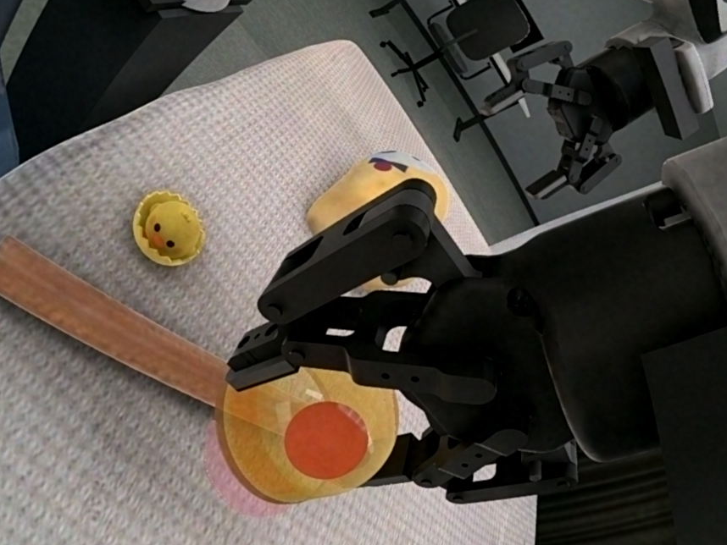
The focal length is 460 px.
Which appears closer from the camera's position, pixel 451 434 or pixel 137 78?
pixel 451 434

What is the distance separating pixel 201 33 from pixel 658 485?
3.496 ft

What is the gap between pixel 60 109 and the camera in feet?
1.361

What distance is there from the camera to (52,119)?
16.74 inches

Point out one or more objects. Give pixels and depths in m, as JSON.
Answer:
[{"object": "brown wooden stick", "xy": [96, 316], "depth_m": 0.186}]

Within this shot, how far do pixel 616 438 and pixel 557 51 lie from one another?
0.362 m

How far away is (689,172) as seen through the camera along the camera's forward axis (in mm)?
90

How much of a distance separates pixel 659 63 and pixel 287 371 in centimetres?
36.8

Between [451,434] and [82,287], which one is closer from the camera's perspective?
[451,434]

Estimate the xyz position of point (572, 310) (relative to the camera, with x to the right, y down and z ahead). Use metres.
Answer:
(0.049, 0.008, 0.100)

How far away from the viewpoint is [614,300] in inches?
3.70

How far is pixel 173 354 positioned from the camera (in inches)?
8.37

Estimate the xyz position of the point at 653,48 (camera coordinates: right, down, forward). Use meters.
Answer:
(0.230, -0.189, 0.288)

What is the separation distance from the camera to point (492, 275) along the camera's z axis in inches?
4.77

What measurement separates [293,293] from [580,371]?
0.080 m

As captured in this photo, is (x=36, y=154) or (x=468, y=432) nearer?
(x=468, y=432)

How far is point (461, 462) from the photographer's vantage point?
0.153 metres

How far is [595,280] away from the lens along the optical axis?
9.9cm
